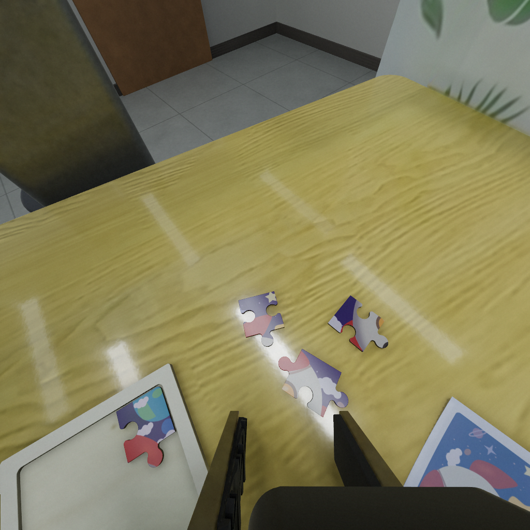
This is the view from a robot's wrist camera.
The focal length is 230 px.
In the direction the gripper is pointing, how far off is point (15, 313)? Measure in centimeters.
About 9.1 centimeters.

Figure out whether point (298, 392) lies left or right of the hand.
Right.

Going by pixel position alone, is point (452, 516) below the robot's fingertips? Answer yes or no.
Yes.

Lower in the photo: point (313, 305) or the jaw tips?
The jaw tips.

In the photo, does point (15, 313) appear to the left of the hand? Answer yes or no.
Yes.

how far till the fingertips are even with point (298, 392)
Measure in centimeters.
About 5.4 centimeters.

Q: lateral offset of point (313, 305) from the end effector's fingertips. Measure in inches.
Right by 1.1 inches.

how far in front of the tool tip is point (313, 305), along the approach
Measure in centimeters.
About 8.1 centimeters.

